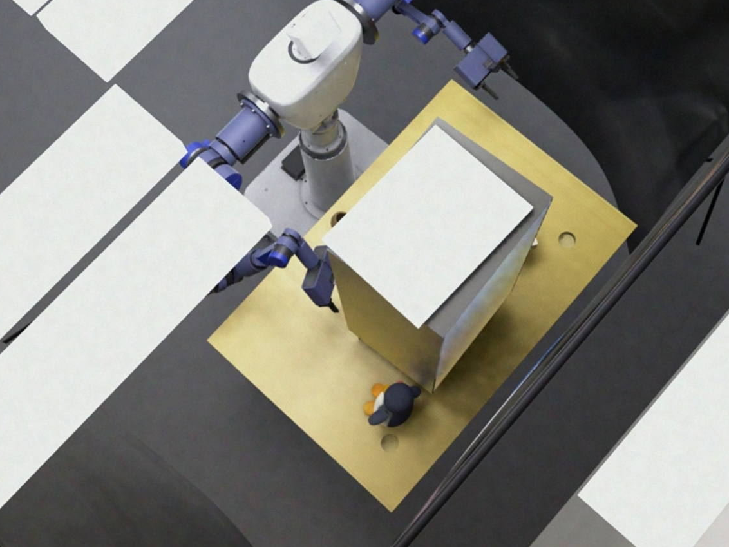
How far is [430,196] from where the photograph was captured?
2055mm

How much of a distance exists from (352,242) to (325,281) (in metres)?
0.589

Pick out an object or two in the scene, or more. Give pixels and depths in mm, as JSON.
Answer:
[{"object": "shelf", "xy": [431, 248], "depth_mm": 2023}, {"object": "toy penguin", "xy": [402, 395], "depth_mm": 2678}]

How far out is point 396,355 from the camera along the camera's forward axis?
8.608 feet

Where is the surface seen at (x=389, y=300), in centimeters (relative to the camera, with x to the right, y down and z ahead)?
(5.4, 5.8, 199.6)

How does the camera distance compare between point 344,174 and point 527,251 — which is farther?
point 344,174

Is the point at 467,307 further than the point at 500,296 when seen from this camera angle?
No

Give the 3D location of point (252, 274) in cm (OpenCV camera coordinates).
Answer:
(-31.8, 0.2, 267.1)

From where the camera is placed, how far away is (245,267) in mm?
2651

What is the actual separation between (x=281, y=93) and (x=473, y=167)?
653 mm

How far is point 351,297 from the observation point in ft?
7.677

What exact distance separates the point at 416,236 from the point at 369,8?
86.6cm

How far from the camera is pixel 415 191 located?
2.060 meters

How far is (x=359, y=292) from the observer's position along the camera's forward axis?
2208 mm

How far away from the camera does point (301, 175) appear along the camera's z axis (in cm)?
355.0

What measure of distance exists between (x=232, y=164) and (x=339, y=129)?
597mm

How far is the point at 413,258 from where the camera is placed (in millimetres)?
2019

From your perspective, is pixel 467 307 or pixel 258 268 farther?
pixel 258 268
